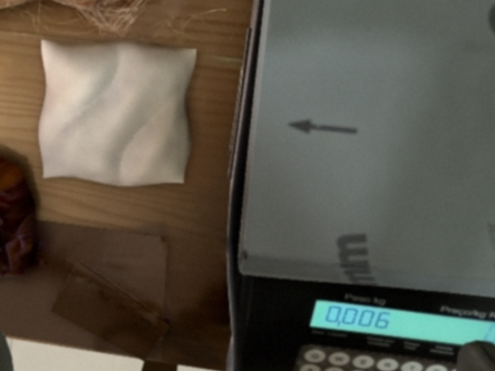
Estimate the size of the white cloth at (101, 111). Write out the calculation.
True size ≈ 13.9 cm
Endpoints: (42, 110), (189, 114)
Apparent size = √((189 - 42)² + (114 - 110)²) = 147 px
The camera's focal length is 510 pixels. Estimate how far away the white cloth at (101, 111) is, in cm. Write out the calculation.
Distance = focal length × true size / apparent size = 510 × 13.9 / 147 = 48.2 cm
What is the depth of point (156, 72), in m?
0.474
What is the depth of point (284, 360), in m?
0.349
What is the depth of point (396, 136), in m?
0.276
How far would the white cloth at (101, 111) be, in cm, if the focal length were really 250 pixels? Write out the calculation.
Distance = focal length × true size / apparent size = 250 × 13.9 / 147 = 23.6 cm
